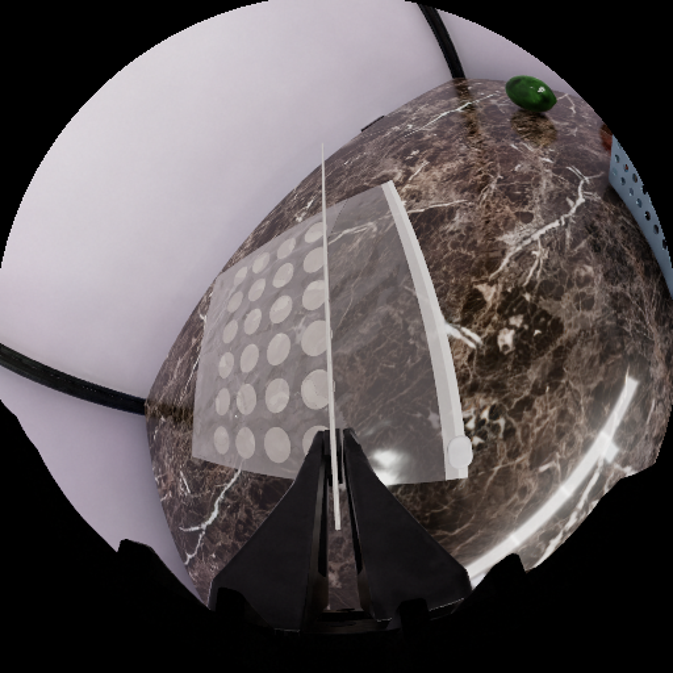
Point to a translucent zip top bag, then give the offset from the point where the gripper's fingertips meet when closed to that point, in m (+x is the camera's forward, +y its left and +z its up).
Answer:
(341, 358), offset (0.072, -0.005, 0.029)

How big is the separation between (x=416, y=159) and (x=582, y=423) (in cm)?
30.3

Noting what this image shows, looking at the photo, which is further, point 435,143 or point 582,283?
point 435,143

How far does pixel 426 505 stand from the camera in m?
0.109

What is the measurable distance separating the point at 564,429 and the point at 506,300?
0.090m

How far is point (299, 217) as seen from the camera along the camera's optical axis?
286 mm

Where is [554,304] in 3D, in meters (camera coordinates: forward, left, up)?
(0.107, -0.142, 0.021)

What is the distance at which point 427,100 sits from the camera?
0.275m

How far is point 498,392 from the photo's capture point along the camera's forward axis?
11.3 centimetres

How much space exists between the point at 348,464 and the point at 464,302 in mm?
128

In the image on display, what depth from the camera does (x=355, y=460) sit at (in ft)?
0.234

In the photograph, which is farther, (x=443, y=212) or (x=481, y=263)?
(x=443, y=212)

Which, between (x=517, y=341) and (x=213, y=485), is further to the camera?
(x=213, y=485)

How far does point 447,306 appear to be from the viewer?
14.8cm

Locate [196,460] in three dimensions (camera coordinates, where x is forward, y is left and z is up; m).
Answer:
(0.229, 0.174, -0.154)

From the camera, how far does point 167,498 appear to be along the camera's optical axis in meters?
0.245

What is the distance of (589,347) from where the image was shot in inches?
3.37

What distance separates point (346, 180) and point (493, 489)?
0.350 metres
